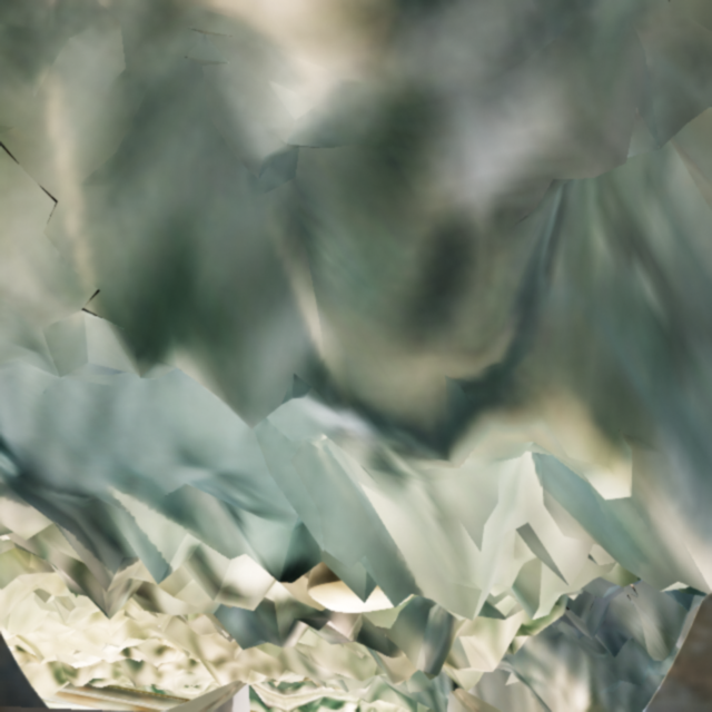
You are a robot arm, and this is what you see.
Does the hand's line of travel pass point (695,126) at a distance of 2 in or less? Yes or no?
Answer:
No.
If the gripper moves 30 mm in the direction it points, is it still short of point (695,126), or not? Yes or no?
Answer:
No.
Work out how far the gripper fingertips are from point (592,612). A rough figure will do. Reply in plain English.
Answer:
Point (592,612) is located 0.16 m from the end effector's fingertips.
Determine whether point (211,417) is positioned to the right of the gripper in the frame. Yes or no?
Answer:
No.
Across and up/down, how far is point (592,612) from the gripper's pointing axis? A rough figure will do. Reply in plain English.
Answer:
To line the gripper up with point (592,612) in its own frame, it should move 0.09 m to the right and 0.08 m down.
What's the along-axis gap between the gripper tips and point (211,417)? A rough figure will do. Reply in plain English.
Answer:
Along the gripper's pointing direction, point (211,417) lies ahead of the fingertips by 0.01 m.
